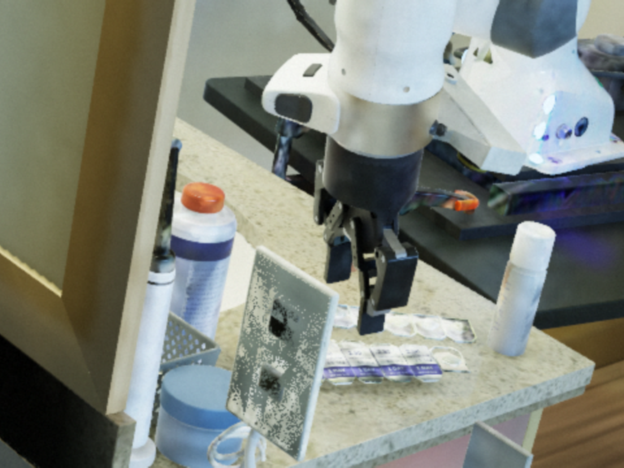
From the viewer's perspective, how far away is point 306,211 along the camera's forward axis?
6.030 feet

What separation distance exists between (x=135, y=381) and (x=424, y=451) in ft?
1.135

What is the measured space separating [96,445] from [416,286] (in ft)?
1.767

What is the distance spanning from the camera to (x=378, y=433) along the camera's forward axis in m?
1.453

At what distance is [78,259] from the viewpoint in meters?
1.230

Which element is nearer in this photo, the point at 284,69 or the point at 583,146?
the point at 284,69

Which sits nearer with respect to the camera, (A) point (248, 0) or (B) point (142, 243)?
(B) point (142, 243)

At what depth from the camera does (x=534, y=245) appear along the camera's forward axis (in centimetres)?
158.2

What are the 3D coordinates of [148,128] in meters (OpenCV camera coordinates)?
(-0.104, -0.067, 1.155)

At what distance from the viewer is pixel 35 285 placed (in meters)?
1.270

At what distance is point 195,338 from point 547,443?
1950 millimetres

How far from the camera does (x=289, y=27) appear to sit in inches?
102.78

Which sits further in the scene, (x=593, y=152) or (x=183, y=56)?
(x=593, y=152)

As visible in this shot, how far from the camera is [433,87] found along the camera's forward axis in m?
1.333

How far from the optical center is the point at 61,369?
1.264m

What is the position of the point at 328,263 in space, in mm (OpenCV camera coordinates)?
(13, 24, 1495)

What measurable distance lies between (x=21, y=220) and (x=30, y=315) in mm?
67
